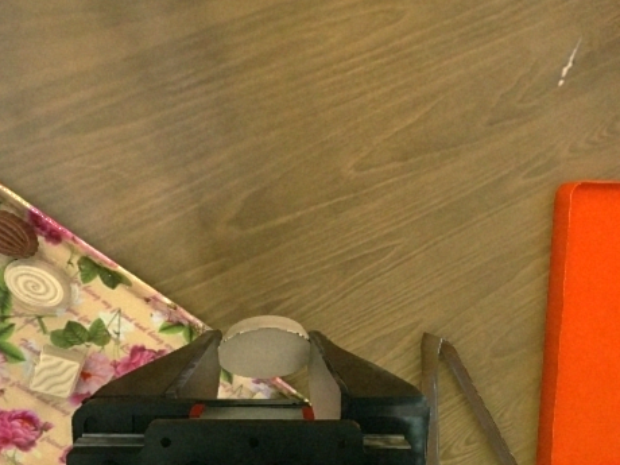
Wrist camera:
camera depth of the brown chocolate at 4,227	26.1 cm
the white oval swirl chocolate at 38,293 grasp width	2.7 cm
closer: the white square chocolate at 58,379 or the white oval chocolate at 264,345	The white oval chocolate
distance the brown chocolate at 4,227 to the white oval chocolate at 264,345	18.3 cm
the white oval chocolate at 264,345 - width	3.8 cm
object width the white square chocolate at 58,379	2.6 cm
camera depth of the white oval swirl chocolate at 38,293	27.3 cm
